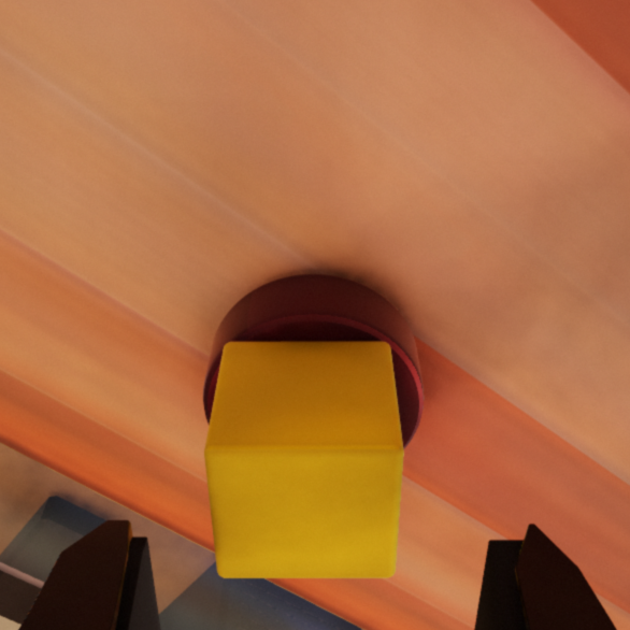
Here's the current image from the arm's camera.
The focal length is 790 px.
The estimated distance from the yellow cube @ (x=332, y=404) to the spot at pixel (x=448, y=616) is 0.112 m.
The yellow cube @ (x=332, y=404) sits 0.125 m from the camera.
The vector from the spot at pixel (x=620, y=266) to the spot at pixel (x=126, y=425) has a length of 0.108 m.
Relative to the camera, the spot at pixel (x=204, y=109) sits at a depth of 0.136 m.
Along the camera's viewing axis, the spot at pixel (x=126, y=425) is 0.175 m out.
The difference in camera distance, the spot at pixel (x=448, y=616) minus the spot at pixel (x=620, y=266), is 0.057 m.
The range from the camera to the spot at pixel (x=67, y=203) is 0.146 m.
